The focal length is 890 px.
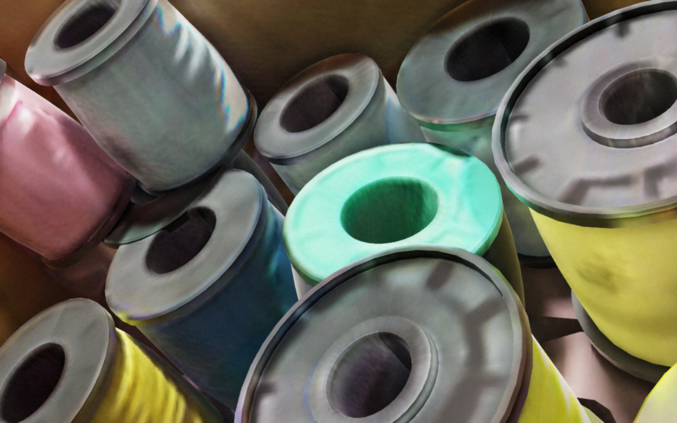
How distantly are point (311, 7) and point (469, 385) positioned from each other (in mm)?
149

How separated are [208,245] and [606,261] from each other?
4.34 inches

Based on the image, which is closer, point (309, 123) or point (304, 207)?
point (304, 207)

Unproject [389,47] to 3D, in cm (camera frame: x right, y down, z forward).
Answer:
(1.6, -5.1, 27.8)

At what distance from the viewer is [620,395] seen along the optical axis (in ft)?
0.725

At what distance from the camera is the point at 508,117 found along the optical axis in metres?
0.202

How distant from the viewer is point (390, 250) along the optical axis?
19.0 centimetres

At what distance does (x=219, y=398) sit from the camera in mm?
267

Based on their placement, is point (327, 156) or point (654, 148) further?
point (327, 156)

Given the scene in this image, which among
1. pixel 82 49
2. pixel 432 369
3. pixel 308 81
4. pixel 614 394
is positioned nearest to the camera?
pixel 432 369

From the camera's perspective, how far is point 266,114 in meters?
0.276

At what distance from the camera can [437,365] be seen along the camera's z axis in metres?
0.166

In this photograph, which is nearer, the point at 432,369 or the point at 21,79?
the point at 432,369

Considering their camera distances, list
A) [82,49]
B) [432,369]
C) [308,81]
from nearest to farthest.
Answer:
[432,369]
[82,49]
[308,81]

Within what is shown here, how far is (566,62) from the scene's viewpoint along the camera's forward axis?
0.673 ft

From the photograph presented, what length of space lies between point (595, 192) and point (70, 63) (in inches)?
5.69

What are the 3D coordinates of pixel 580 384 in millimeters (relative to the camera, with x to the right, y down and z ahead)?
(62, 44, 229)

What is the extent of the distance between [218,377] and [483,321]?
11.1 centimetres

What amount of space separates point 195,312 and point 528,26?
116mm

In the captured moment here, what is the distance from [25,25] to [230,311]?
126mm

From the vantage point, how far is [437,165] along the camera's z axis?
0.229 meters

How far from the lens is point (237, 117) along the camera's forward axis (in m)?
0.273

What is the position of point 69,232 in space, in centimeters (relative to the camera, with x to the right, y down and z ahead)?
(-8.2, 0.6, 27.2)
